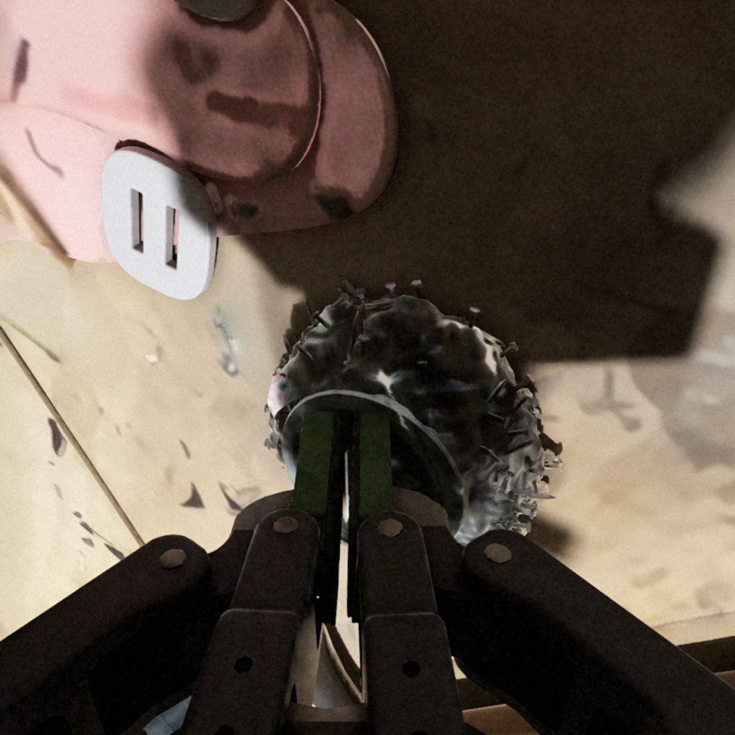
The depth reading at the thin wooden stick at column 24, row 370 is 263 millimeters.
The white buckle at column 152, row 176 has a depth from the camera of 170 millimeters.
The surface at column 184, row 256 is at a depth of 183 millimeters.
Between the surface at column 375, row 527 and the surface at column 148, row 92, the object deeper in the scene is the surface at column 148, row 92.
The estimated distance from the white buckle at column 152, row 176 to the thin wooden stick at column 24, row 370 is 144 millimeters.
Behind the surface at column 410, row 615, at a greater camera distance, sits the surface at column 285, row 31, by 55 millimeters.
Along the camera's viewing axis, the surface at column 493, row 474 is 150 millimeters out.
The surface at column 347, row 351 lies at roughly 150 millimeters from the camera.
